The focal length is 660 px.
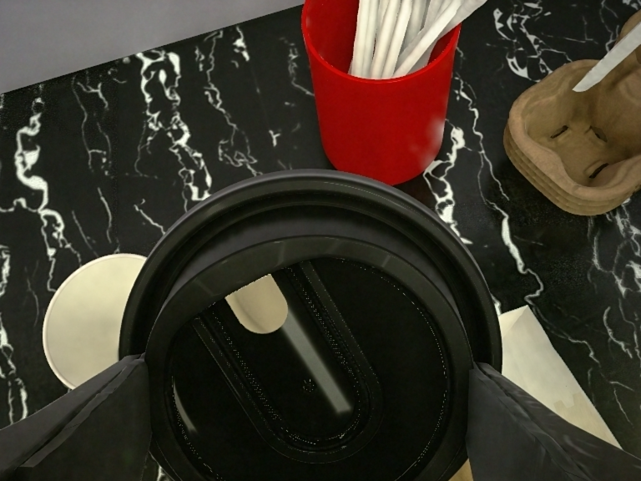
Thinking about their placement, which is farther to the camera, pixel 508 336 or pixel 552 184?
pixel 552 184

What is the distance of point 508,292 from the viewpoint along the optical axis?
522 millimetres

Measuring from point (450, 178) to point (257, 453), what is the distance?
44.4cm

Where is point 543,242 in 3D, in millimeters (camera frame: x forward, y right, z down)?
(534, 180, 2)

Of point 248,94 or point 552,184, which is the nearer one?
point 552,184

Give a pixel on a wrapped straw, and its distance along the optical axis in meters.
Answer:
[358,69], 0.510 meters

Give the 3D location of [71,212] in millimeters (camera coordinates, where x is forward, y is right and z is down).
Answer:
(582, -219, -25)

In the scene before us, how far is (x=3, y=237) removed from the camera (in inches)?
22.79

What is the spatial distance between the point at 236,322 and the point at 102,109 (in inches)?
20.87

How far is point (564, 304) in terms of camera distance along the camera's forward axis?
0.515 meters

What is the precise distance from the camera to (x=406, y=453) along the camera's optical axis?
0.147 metres

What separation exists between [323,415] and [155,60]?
55.3cm

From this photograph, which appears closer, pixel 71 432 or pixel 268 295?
pixel 71 432

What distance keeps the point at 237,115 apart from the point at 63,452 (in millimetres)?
526

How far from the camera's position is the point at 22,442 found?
0.095m

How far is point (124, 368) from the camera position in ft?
0.429

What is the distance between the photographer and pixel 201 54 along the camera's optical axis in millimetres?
629

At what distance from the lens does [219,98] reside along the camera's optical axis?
2.002 feet
